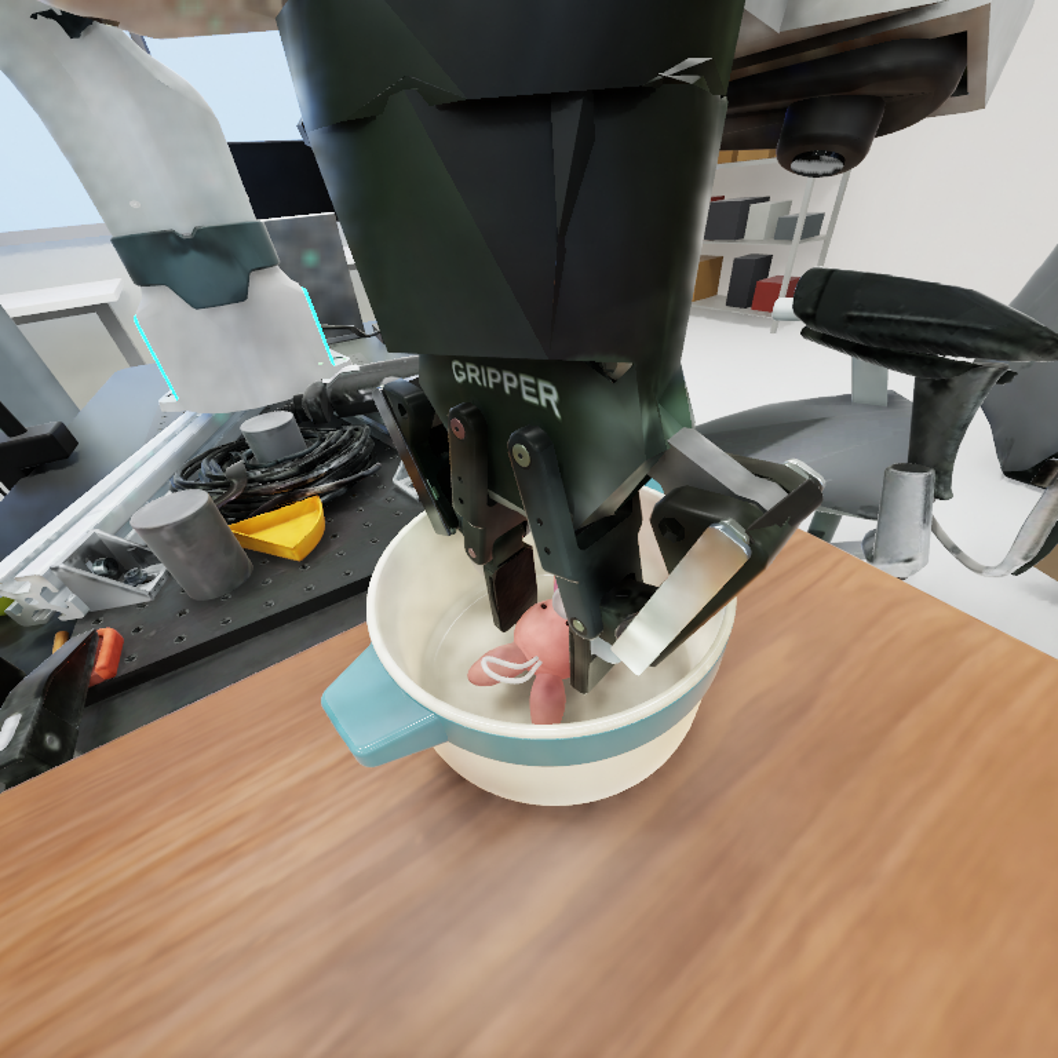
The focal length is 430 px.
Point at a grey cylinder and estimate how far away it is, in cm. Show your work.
Position in the image: (182, 539)
Opposite edges: (161, 497), (225, 593)
Size in the image = sqrt((225 - 161)^2 + (593 - 497)^2) = 115 px
Physical size: about 7.3 cm
Distance = focal length * physical size / size in the image = 430 * 7.3 / 115 = 27.3 cm
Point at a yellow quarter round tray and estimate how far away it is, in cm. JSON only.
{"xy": [280, 537], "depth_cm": 33.1}
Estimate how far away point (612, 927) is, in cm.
12.2
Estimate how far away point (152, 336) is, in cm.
38.9
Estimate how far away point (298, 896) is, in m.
0.133
